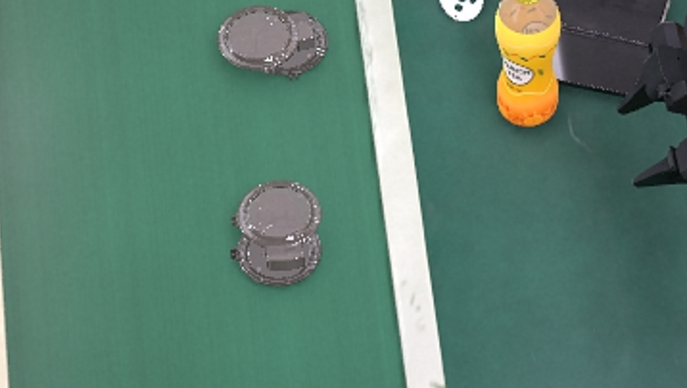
Along the camera's viewing axis, the orange drink bottle @ (534, 31) is 4.15 m out.
Along the camera's viewing axis, the surface at (148, 139) is 4.31 m out.
Along the camera's viewing axis, the grey-brown metallic component @ (265, 221) is 4.21 m out.
Along the camera's viewing axis, the surface at (70, 300) is 4.19 m out.
